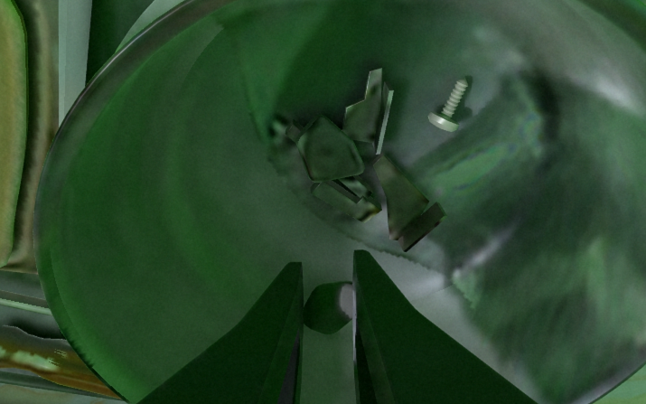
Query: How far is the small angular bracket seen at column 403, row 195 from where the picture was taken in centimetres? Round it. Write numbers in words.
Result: fourteen centimetres
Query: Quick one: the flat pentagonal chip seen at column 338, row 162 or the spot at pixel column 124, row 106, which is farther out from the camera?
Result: the flat pentagonal chip seen at column 338, row 162
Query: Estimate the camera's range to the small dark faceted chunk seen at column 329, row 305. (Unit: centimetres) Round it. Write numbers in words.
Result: twelve centimetres
